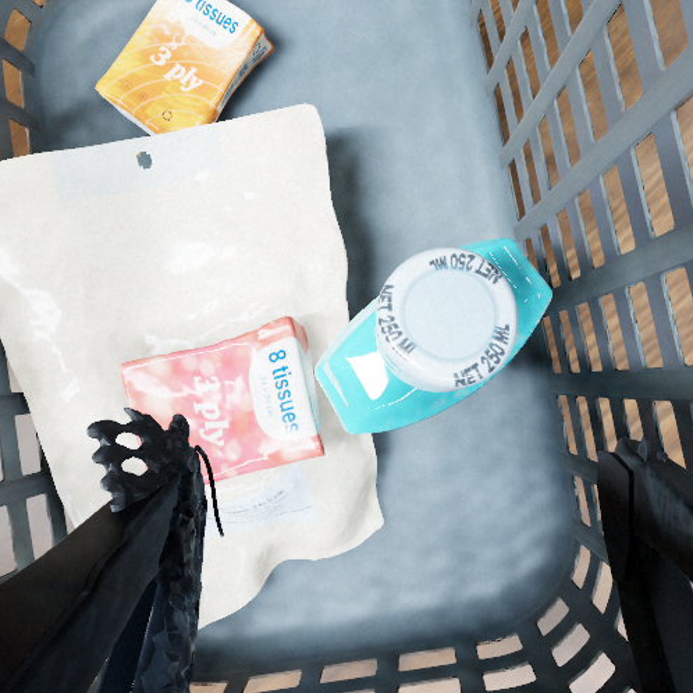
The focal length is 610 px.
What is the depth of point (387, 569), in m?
0.300
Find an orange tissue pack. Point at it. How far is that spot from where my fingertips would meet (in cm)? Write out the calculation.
Where the fingertips would meet: at (400, 479), depth ≈ 10.4 cm
Orange tissue pack: at (198, 42), depth ≈ 30.6 cm
Ahead = object depth - fingertip depth = 30.6 - 10.4 = 20.2 cm
Right of the fingertips ≈ -8.7 cm
Down from the fingertips ≈ -17.1 cm
Straight-line distance = sqrt(ahead^2 + right^2 + down^2) = sqrt(20.2^2 + (-8.7)^2 + (-17.1)^2) = 27.9 cm
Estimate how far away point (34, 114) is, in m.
0.316
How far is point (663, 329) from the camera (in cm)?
17.1
